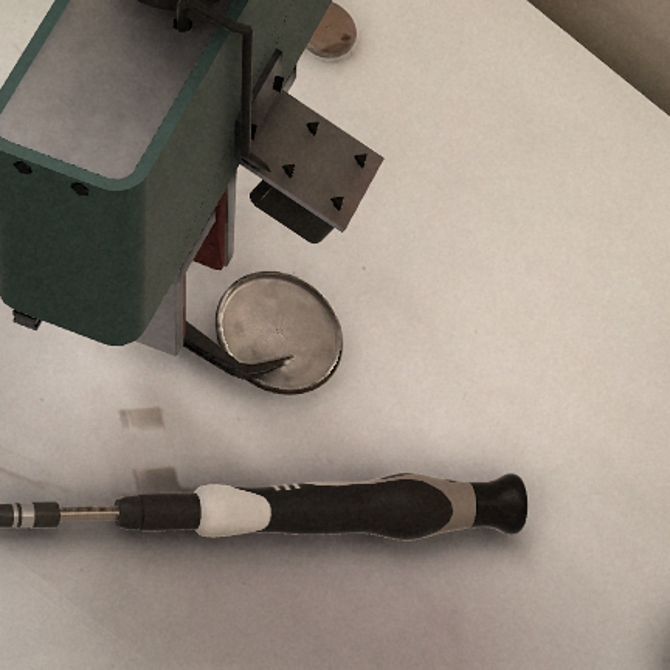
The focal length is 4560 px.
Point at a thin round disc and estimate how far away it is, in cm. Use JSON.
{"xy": [300, 328], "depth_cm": 135.8}
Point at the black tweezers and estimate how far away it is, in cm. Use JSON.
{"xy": [216, 355], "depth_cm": 133.7}
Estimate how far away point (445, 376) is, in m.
1.371
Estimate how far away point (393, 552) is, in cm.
133.8
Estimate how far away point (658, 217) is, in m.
1.423
